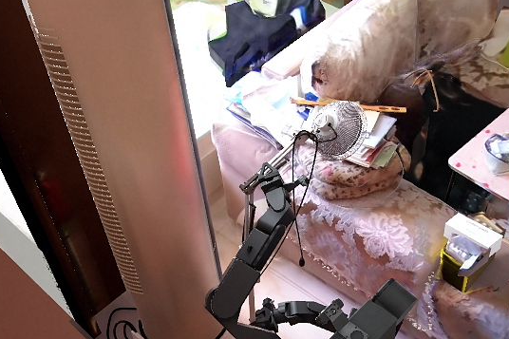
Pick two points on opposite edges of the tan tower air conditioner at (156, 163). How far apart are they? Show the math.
Real size ≈ 36.3 cm
Edges: (85, 177), (199, 155)
Size in pixels = √((199 - 85)² + (177 - 155)²) = 116 px
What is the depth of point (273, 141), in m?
2.863
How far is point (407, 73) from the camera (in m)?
3.111
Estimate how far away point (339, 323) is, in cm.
213.4
